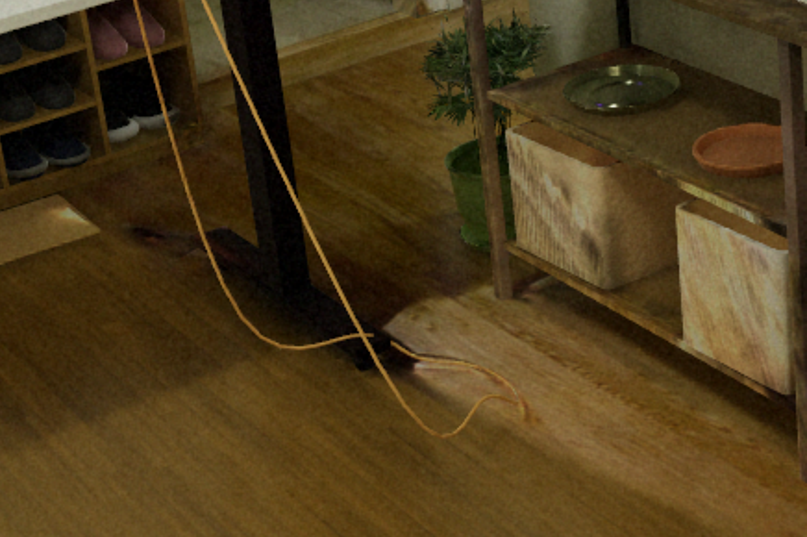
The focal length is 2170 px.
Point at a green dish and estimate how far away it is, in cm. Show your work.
Pixel: (587, 89)
Edges: (562, 90), (679, 90)
Apparent span = 679 - 562 = 117 px
Physical span ≈ 20.9 cm
Distance from the camera = focal length · physical span / apparent span = 2170 · 20.9 / 117 = 387.6 cm
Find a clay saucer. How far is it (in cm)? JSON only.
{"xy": [746, 154], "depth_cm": 349.2}
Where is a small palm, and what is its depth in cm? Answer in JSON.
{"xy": [458, 56], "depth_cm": 409.7}
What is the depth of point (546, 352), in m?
3.875
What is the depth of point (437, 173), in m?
4.680
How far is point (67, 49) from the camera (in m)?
4.755
